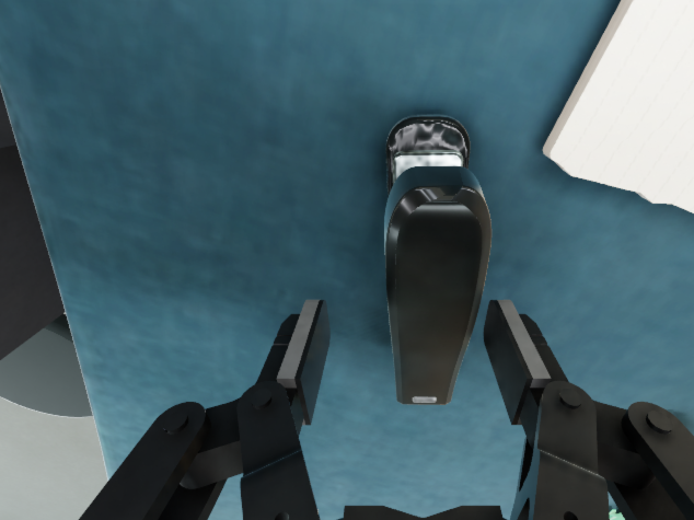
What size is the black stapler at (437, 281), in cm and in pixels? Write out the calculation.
Actual size ≈ 12.1 cm
Edges: (437, 114), (437, 405)
Size in pixels = 405 - 114 = 291 px
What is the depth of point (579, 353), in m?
0.181
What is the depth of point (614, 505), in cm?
27.3
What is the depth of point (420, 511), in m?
0.291
